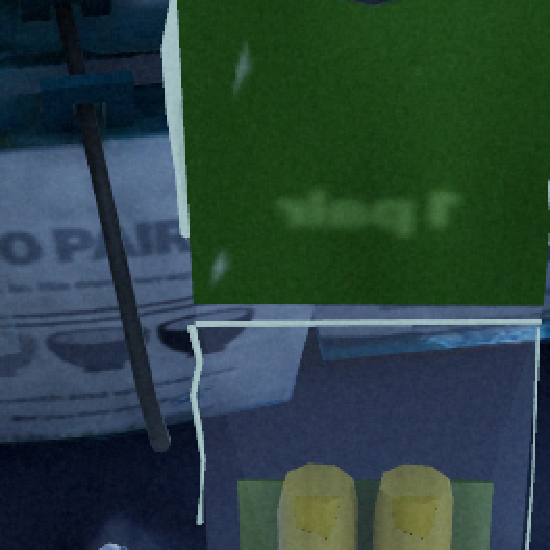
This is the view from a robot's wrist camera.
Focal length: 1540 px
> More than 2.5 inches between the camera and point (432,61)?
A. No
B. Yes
B
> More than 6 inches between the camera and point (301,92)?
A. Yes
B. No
B
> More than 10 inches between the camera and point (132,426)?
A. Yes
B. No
A
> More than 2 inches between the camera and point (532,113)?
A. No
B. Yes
B
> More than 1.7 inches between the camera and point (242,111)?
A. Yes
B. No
A
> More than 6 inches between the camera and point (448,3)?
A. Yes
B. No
B
